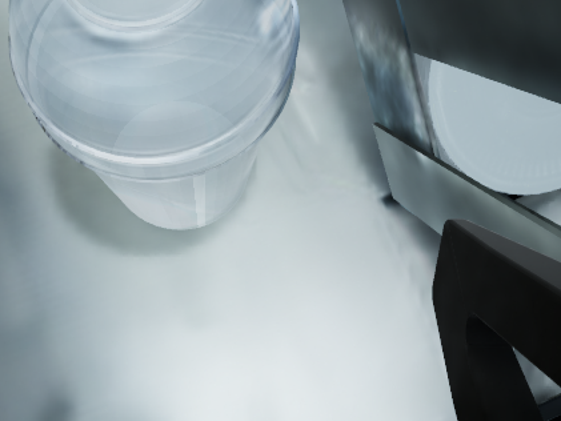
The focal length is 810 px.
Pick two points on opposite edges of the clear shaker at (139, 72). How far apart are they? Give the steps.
True span ≈ 8.7 cm
Edge pixels: (16, 80), (295, 62)
Apparent span = sqrt((295 - 16)^2 + (80 - 62)^2) = 280 px
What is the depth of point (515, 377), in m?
0.103
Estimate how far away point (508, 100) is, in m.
0.306
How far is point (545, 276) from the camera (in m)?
0.085
